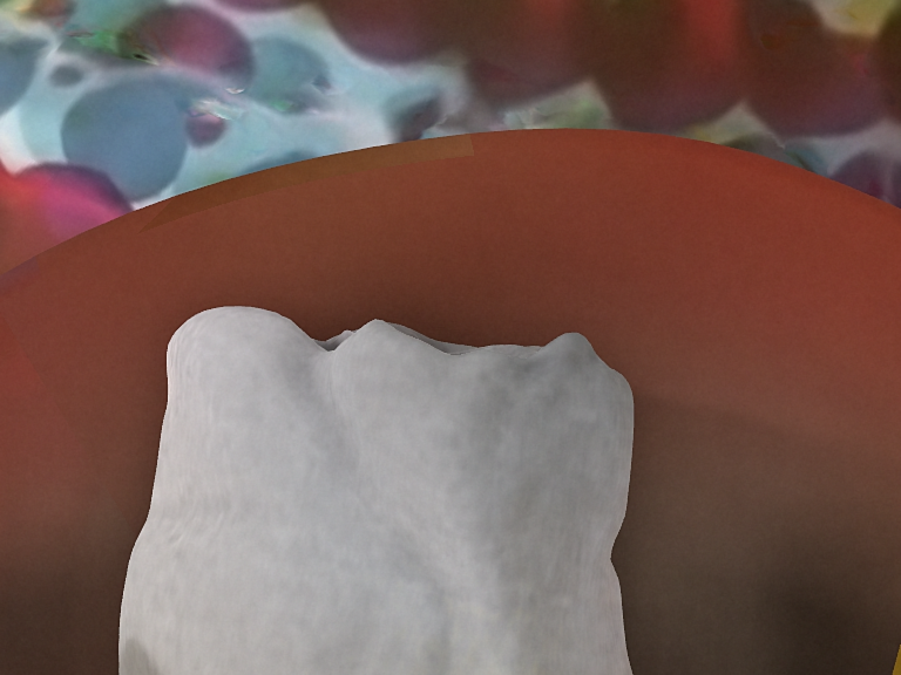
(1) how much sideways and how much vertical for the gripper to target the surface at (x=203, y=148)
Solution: Correction is 45 millimeters left and 24 millimeters up.
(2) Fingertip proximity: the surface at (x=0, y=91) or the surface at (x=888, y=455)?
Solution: The surface at (x=888, y=455).
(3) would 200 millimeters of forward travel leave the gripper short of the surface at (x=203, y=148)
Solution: nope
